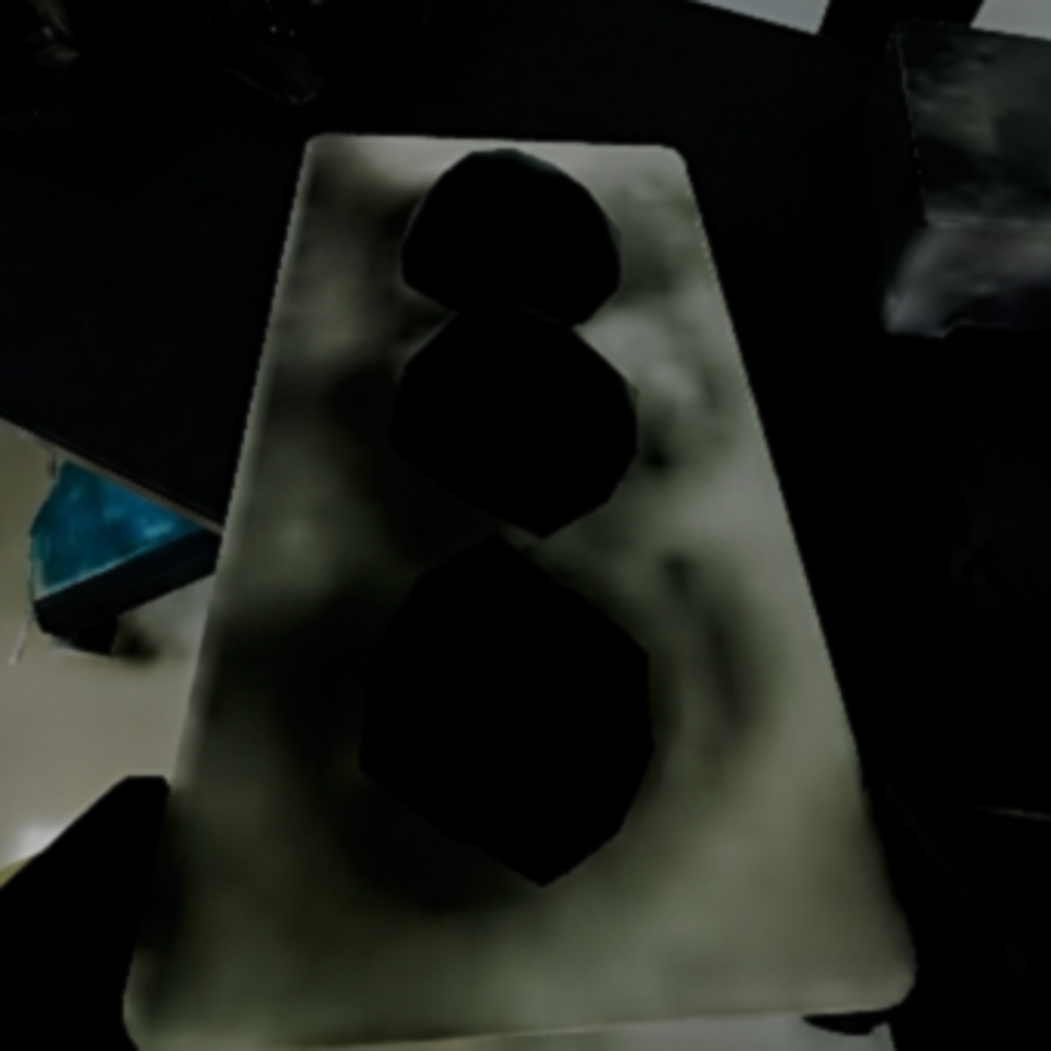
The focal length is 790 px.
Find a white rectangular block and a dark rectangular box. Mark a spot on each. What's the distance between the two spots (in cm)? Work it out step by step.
White rectangular block: pixel (449, 576), depth ≈ 9.9 cm
Dark rectangular box: pixel (1049, 230), depth ≈ 18.8 cm
Difference across the image ≈ 14.9 cm
Depth difference = 18.8 - 9.9 = 8.9 cm
Distance = √(difference across the image² + depth difference²) = √(14.9² + 8.9²) = 17.4 cm
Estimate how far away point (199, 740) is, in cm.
9.3
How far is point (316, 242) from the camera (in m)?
0.149
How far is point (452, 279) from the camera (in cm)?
13.2
